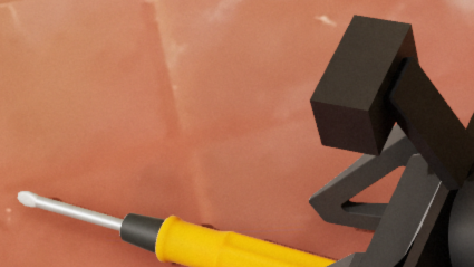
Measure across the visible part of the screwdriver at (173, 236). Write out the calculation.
True size ≈ 2.0 cm
Opposite edges: (167, 262), (179, 218)
Apparent size = √((179 − 167)² + (262 − 218)²) = 46 px
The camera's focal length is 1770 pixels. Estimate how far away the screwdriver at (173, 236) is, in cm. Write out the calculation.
Distance = focal length × true size ÷ apparent size = 1770 × 2.0 ÷ 46 = 77.0 cm
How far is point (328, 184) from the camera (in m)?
0.737
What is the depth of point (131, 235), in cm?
76.3
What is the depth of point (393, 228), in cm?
66.3
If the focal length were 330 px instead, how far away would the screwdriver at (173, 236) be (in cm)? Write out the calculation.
Distance = focal length × true size ÷ apparent size = 330 × 2.0 ÷ 46 = 14.3 cm
